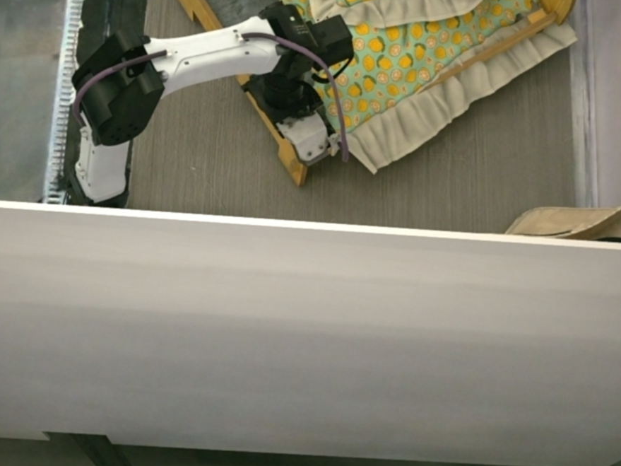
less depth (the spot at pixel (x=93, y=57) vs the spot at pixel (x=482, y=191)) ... The spot at pixel (x=93, y=57).
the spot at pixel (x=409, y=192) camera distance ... 189 centimeters.
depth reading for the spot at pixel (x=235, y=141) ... 190 centimeters.
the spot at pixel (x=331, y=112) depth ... 178 centimeters.
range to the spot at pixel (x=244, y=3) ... 187 centimeters.
